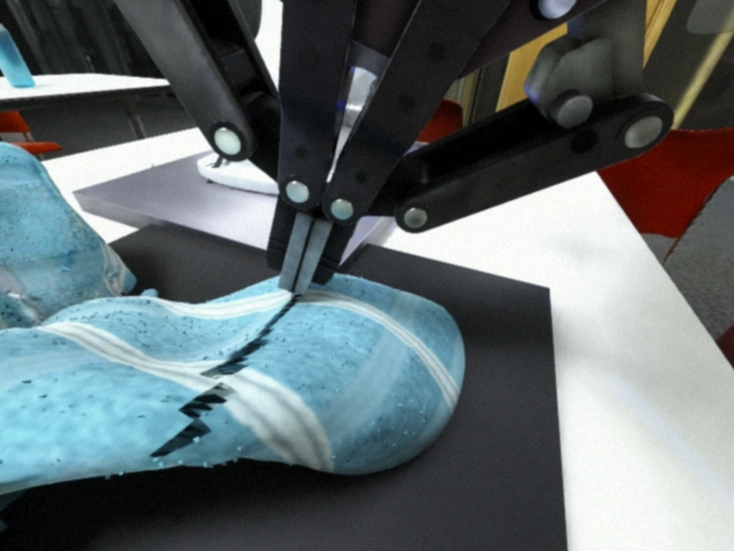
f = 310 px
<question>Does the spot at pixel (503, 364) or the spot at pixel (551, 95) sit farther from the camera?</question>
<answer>the spot at pixel (503, 364)</answer>
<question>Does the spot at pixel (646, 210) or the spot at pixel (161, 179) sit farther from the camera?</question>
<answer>the spot at pixel (646, 210)</answer>
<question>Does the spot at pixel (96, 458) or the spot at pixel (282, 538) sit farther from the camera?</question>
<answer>the spot at pixel (282, 538)</answer>
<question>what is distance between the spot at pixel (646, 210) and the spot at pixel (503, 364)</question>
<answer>about 920 millimetres</answer>
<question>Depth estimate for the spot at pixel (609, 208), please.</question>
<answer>about 290 millimetres</answer>
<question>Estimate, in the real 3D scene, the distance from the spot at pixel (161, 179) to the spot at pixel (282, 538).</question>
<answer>about 296 millimetres</answer>
